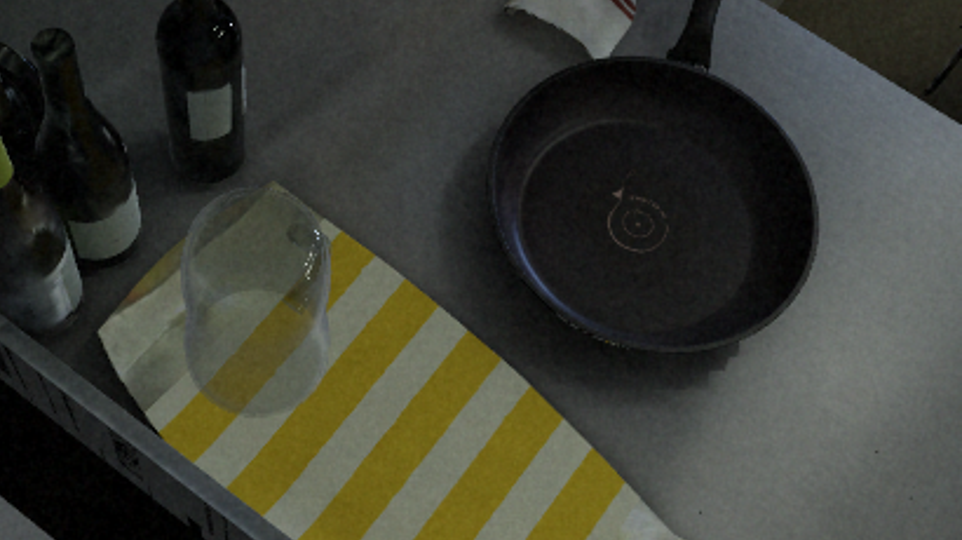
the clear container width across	109 mm.
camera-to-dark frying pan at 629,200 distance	1255 mm.
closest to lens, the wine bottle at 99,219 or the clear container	The clear container.
